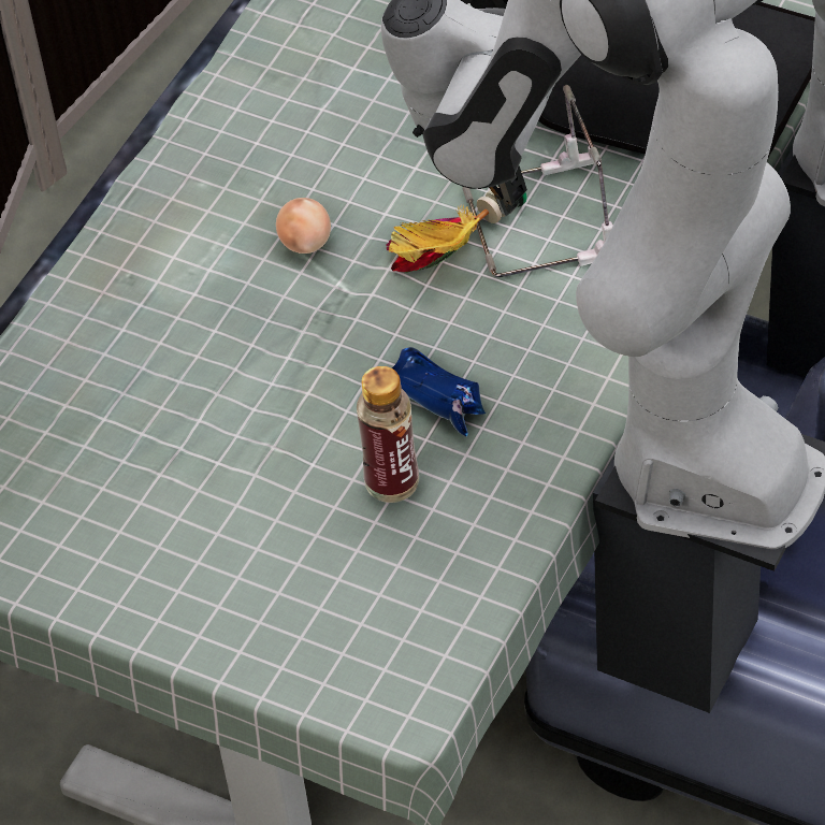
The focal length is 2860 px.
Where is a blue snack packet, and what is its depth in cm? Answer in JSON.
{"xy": [442, 400], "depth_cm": 304.7}
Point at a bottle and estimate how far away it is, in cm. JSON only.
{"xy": [394, 444], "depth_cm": 292.6}
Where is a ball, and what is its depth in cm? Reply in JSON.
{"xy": [305, 231], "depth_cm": 318.6}
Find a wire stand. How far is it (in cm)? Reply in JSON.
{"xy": [573, 162], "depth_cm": 328.8}
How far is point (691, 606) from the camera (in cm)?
308.5
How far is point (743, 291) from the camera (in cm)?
279.4
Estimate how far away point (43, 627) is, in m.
2.92
